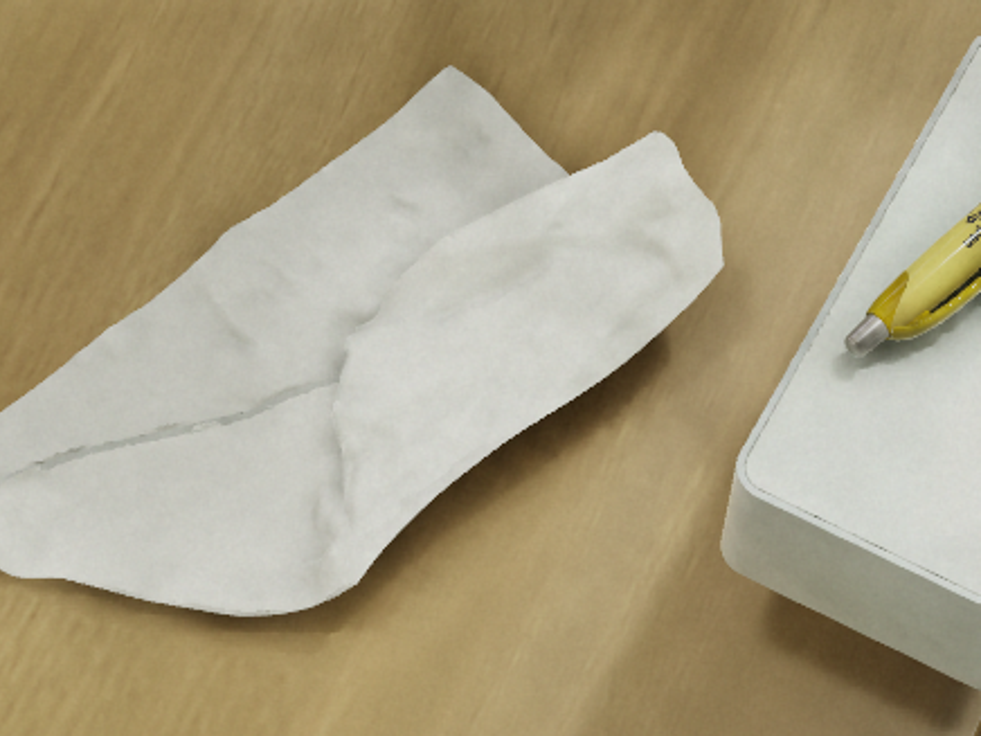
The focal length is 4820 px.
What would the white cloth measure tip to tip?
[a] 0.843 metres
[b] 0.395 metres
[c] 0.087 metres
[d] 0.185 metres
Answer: [d]
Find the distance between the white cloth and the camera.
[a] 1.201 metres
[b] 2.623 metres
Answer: [a]
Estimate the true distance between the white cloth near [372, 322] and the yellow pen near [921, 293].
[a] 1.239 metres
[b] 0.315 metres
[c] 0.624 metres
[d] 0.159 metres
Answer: [d]
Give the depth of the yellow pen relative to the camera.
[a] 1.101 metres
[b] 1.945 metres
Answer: [a]
